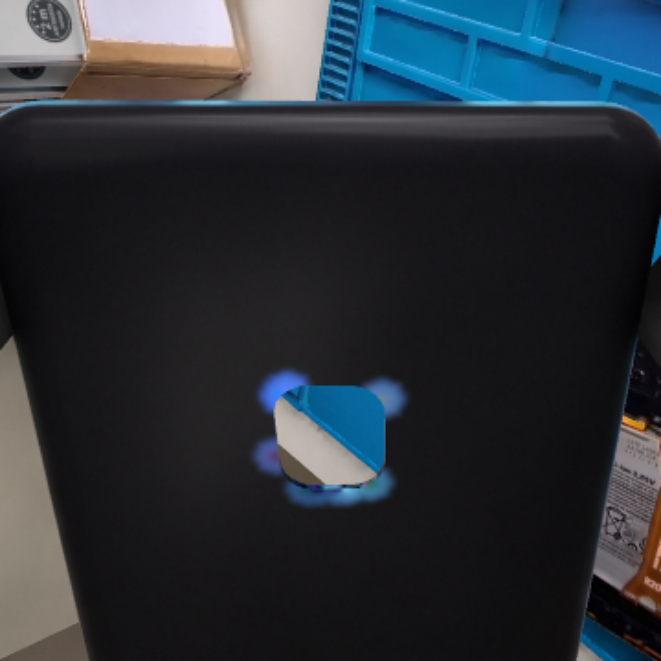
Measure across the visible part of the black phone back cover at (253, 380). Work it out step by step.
Actual span ≈ 6.9 cm
Opposite edges: (24, 380), (629, 380)
Apparent span = 629 - 24 = 605 px
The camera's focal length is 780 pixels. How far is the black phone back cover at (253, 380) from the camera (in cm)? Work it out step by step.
Distance = focal length × actual span / apparent span = 780 × 6.9 / 605 = 8.9 cm
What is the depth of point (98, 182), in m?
0.08
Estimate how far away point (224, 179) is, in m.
0.08
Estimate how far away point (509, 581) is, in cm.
10.3
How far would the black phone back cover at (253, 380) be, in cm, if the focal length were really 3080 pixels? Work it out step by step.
Distance = focal length × actual span / apparent span = 3080 × 6.9 / 605 = 35.1 cm
